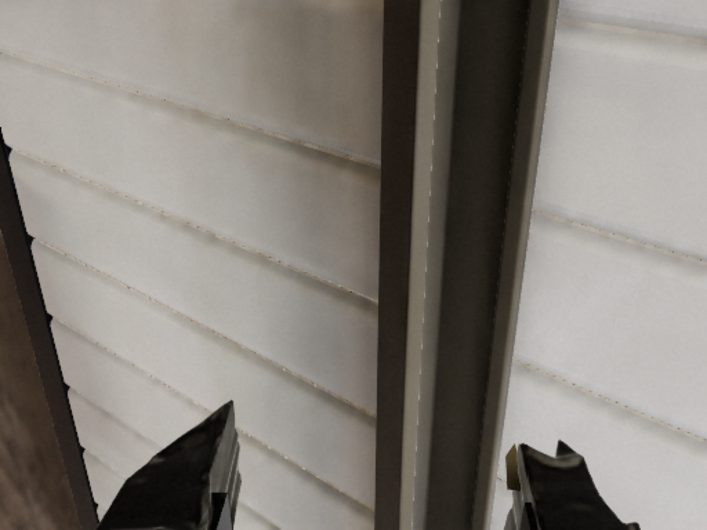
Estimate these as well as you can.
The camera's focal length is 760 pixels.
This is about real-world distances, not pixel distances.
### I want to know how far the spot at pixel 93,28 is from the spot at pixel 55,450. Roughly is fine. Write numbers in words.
thirty-three centimetres

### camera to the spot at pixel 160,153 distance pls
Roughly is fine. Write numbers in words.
seventeen centimetres

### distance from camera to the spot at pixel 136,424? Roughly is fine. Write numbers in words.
twenty-three centimetres

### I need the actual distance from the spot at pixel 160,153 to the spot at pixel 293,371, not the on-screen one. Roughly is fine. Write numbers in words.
six centimetres

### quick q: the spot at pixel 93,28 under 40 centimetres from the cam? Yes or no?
yes

